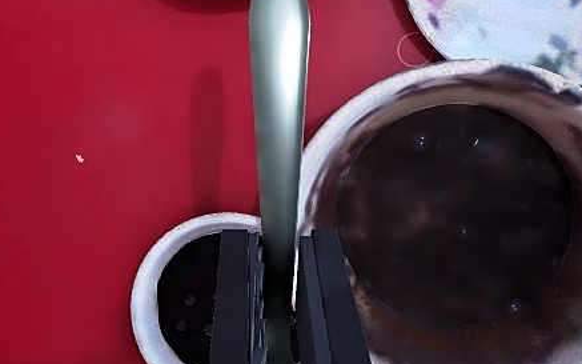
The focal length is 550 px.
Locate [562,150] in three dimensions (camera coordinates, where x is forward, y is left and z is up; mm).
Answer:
(217, -101, 13)

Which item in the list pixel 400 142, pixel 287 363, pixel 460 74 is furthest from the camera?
pixel 400 142

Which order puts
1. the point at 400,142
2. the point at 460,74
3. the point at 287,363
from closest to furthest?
the point at 287,363 → the point at 460,74 → the point at 400,142

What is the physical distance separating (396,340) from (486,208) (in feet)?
0.207

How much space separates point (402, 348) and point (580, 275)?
72mm

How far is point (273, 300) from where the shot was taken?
0.145 meters

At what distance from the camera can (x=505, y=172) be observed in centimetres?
22.4

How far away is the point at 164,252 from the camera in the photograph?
0.243m

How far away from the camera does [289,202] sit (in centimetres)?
14.2

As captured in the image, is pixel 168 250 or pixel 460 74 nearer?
pixel 460 74

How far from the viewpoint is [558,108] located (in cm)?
19.9

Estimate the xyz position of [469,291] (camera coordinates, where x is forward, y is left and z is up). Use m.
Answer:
(0.234, -0.071, -0.043)

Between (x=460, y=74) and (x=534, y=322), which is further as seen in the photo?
(x=534, y=322)

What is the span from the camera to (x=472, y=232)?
23.0cm

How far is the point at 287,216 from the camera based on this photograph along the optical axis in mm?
142

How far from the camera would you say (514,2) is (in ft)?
0.739

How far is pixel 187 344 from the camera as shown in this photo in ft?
0.837

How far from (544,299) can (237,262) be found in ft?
0.490

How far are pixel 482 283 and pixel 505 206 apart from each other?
3.3cm

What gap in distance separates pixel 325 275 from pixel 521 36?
0.151m

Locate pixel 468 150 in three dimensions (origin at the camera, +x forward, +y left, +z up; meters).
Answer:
(0.223, -0.069, 0.013)

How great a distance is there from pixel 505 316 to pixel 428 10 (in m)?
0.126
